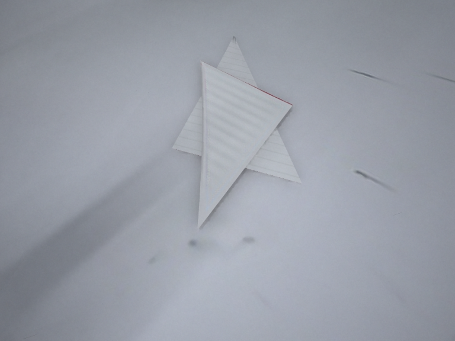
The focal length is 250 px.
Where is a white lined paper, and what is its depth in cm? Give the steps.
Pixel: (281, 162)
Endpoints: (255, 170), (289, 155)
Size in pixels = √((289 - 255)² + (170 - 155)²) = 37 px
Real size ≈ 2.5 cm
Distance = focal length · real size / size in pixels = 250 · 2.5 / 37 = 16.9 cm
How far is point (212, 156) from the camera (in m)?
0.16
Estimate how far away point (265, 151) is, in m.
0.17
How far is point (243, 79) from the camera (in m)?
0.20
